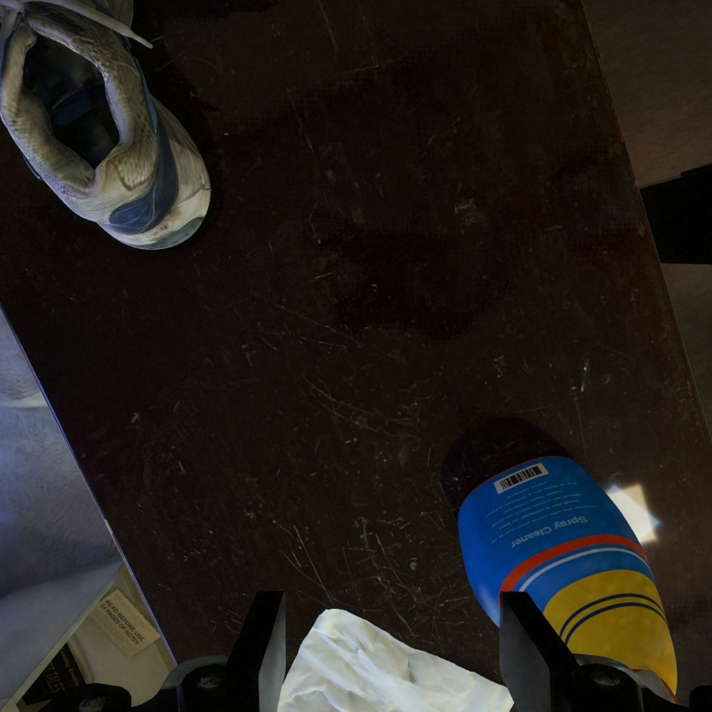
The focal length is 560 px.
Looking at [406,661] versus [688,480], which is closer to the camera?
[688,480]

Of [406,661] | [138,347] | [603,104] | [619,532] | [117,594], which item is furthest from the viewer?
[117,594]

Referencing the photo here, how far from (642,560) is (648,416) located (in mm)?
152

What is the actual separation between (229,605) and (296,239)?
1.026 feet

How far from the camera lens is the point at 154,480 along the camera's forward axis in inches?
18.00

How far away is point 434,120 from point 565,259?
0.459 feet

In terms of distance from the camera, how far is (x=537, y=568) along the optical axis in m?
0.321

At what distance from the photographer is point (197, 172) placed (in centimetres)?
38.9

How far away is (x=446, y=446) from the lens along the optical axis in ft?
1.453

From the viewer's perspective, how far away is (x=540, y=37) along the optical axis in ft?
1.269

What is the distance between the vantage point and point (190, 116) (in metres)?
0.405

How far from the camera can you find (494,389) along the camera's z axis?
43.3cm

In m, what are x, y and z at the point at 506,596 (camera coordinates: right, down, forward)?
(0.038, 0.060, 0.138)

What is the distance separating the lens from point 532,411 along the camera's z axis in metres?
0.435

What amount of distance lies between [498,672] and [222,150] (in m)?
0.482

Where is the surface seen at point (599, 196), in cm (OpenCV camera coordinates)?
(17.7, -11.6, 40.4)

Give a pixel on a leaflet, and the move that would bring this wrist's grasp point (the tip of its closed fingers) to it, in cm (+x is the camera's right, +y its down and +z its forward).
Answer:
[128, 630], offset (-53.4, 56.3, 113.3)

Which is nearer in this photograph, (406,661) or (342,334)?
(342,334)
